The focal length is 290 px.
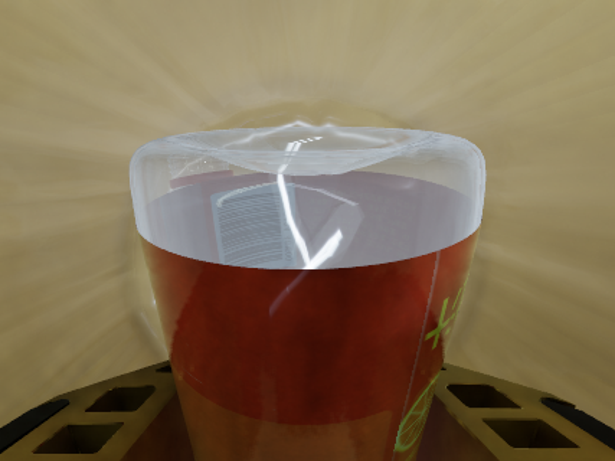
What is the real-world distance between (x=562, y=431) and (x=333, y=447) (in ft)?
0.13

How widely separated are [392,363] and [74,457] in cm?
5.1

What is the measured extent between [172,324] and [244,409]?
0.052 feet

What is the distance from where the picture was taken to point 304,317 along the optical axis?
0.03 m

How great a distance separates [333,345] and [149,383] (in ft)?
0.18

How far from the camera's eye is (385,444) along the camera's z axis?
45mm

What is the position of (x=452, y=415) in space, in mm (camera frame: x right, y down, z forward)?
(27, 35, 55)

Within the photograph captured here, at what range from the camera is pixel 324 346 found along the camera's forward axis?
0.03 meters

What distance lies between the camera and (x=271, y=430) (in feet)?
0.13

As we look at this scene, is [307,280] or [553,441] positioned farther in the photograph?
[553,441]

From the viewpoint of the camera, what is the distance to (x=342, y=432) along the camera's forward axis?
0.04 meters

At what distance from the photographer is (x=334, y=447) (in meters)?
0.04

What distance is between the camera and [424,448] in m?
0.07

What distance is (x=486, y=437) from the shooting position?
0.161 feet

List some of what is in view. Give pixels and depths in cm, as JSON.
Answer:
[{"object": "plastic bottle", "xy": [303, 311], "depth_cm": 3.2}]

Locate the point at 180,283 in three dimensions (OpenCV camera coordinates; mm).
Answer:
(-16, 7, 35)

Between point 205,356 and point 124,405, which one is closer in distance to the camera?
point 205,356
